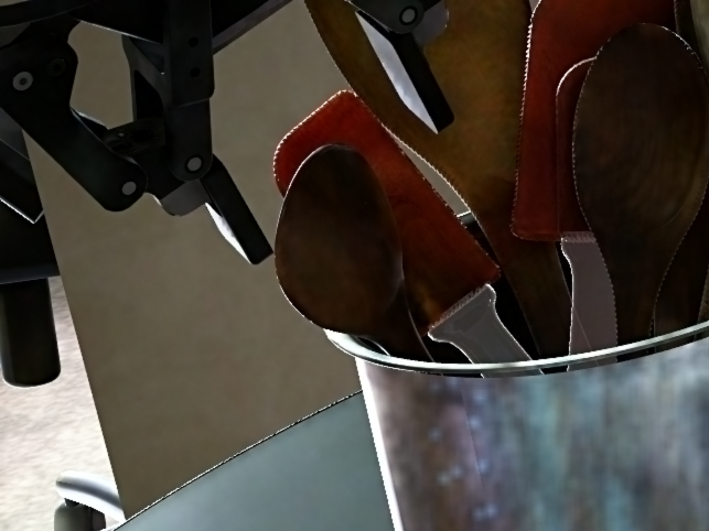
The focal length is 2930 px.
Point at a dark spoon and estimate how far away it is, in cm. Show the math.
Pixel: (631, 85)
Endpoints: (574, 185), (706, 185)
Size in pixels = 706 - 574 = 132 px
Actual size ≈ 3.8 cm
Depth = focal length · actual size / size in pixels = 2930 · 3.8 / 132 = 84.3 cm
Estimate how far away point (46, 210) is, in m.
1.706
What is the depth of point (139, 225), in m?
1.701
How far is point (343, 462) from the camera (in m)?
1.133
